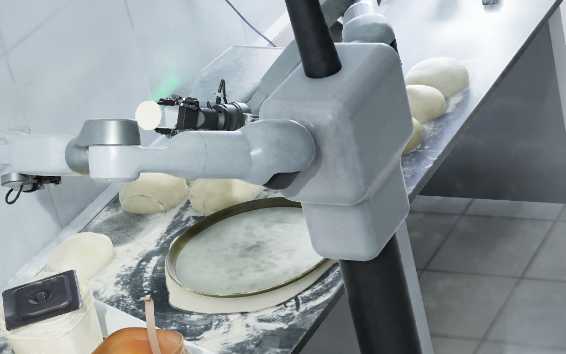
What is the depth value of the pale flattened dough sheet located at (205, 303)?
Answer: Approx. 3.67 metres.
Which sits further from the lens, the spot at (268, 71) or the ladle located at (152, 335)?
Answer: The spot at (268, 71).
the depth at the round metal pizza pan located at (218, 256)?
Answer: Approx. 3.83 metres.
What is the depth value of the small pale dough ball located at (147, 109)?
Answer: Approx. 3.63 metres.
is the spot at (432, 277) nearer to camera compared to the spot at (256, 301)
Write 1 for yes and 0 for no.
Answer: 0
